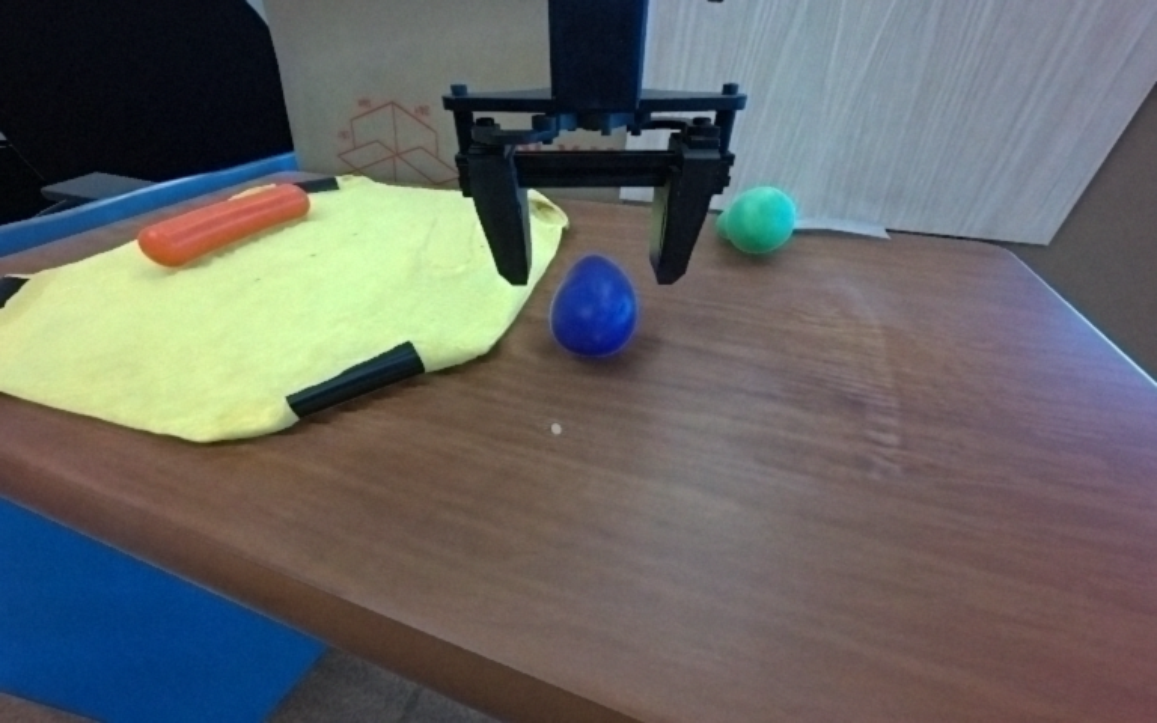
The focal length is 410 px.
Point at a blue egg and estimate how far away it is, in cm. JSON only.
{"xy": [598, 315], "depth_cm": 16.3}
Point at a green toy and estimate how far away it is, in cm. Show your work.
Position in the image: (761, 220)
Edge pixels: (737, 198), (782, 243)
Apparent span = sqrt((782 - 737)^2 + (243 - 198)^2) = 64 px
Actual span: about 4.0 cm
Distance from the camera = focal length * actual span / apparent span = 410 * 4.0 / 64 = 25.6 cm
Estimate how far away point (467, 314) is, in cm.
21.5
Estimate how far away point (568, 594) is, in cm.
11.0
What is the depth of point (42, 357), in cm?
18.7
